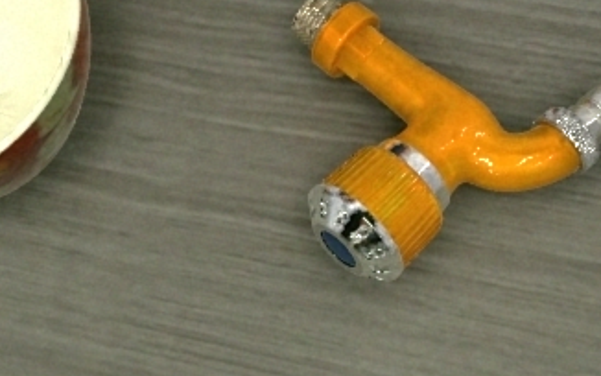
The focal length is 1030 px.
1. What is the distance between pixel (17,338) and the orange water faucet @ (377,235), measured point to point (inches)? Leave out the unit.
5.2
2. Of pixel (196,109) and the orange water faucet @ (377,235), which is a longer way from the camera?
pixel (196,109)
3. How far from the camera would you say pixel (17,338) is (inches)? Leave out the unit.
13.9
4. How far is pixel (264,181) from where the picture was taken (inches)? Leave out the unit.
14.4
5. Length of the straight line joining pixel (448,87) and pixel (264,181) (inches)? Leave out the unit.
2.9
6. Can you tell how far pixel (561,98) is from the camera (inches)? Leave out the unit.
14.3
7. depth of pixel (216,146)
(in inches) Leave out the unit.
14.6
